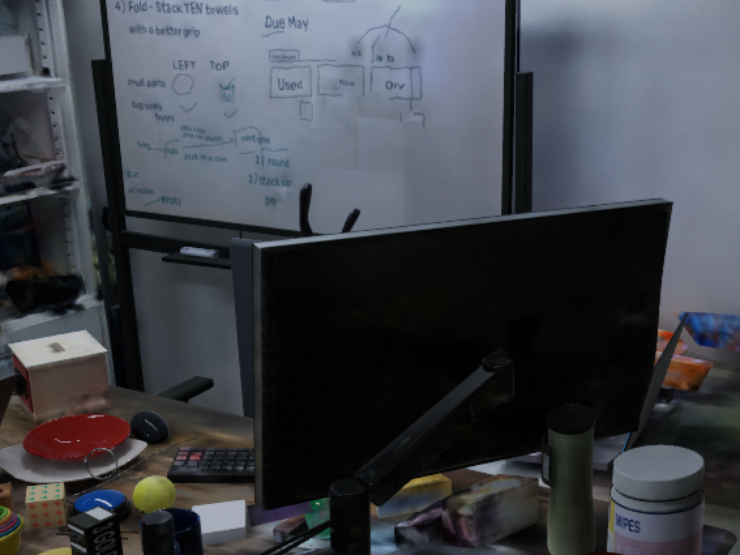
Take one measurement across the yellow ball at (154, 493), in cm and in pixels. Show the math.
True size ≈ 6.3 cm
Edges: (133, 499), (174, 488)
Size in the image = sqrt((174 - 133)^2 + (499 - 488)^2) = 42 px
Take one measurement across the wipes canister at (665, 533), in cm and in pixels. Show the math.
True size ≈ 11.8 cm
Edges: (608, 532), (701, 535)
Size in the image = sqrt((701 - 608)^2 + (535 - 532)^2) = 93 px
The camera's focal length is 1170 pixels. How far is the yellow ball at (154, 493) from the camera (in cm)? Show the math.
Distance from the camera = focal length * true size / size in the image = 1170 * 6.3 / 42 = 175.5 cm
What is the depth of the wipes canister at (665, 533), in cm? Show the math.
Distance from the camera = focal length * true size / size in the image = 1170 * 11.8 / 93 = 148.5 cm
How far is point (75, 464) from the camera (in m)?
1.974
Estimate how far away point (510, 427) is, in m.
1.679
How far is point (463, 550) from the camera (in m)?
1.681
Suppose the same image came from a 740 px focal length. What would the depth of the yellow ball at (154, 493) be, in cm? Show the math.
Distance from the camera = focal length * true size / size in the image = 740 * 6.3 / 42 = 111.0 cm
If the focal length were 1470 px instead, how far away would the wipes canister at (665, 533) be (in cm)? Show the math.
Distance from the camera = focal length * true size / size in the image = 1470 * 11.8 / 93 = 186.5 cm
